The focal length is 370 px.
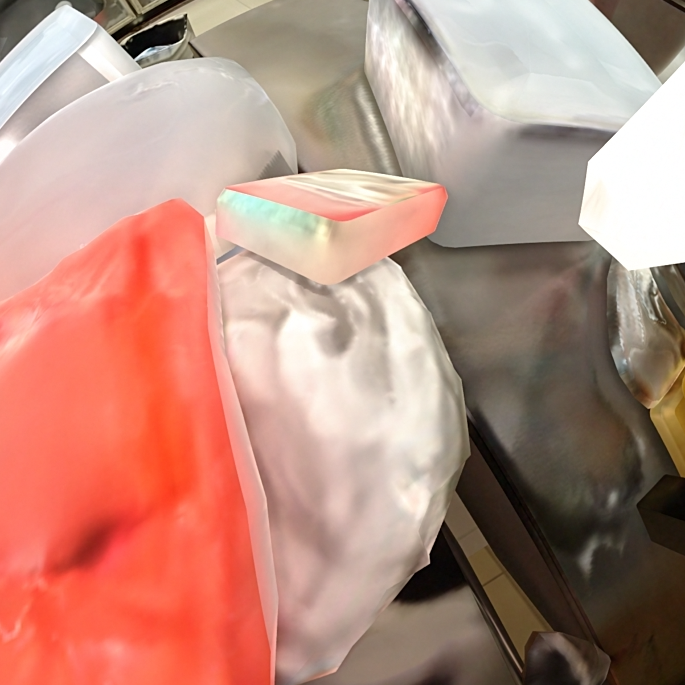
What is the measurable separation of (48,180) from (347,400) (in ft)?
0.585

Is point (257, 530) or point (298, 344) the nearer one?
point (257, 530)

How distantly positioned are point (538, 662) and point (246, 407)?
20.9 centimetres

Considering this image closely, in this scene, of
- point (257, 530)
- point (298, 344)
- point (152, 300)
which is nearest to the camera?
point (257, 530)

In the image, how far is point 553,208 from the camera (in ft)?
0.469

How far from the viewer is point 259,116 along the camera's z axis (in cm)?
16.2

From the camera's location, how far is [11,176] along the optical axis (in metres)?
0.133

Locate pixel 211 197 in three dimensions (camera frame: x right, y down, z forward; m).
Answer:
(-0.059, -0.065, 0.151)

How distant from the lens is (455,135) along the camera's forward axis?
116mm

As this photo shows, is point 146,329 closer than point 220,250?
Yes

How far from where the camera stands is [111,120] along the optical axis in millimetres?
139

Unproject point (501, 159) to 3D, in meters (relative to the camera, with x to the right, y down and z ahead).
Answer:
(0.056, -0.065, 0.111)

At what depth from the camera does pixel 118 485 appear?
0.198 ft

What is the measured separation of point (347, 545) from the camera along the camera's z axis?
97 mm

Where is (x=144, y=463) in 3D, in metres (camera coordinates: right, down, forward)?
(-0.040, 0.024, 0.065)

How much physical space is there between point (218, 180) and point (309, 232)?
0.067 meters

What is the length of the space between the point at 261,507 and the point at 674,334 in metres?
0.215

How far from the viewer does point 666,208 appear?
3.4cm

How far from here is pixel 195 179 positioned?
146 millimetres

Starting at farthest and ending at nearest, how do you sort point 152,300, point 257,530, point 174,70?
point 174,70
point 152,300
point 257,530

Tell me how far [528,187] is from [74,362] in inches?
6.51

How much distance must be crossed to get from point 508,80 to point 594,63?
60 millimetres

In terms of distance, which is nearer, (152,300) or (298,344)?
(152,300)
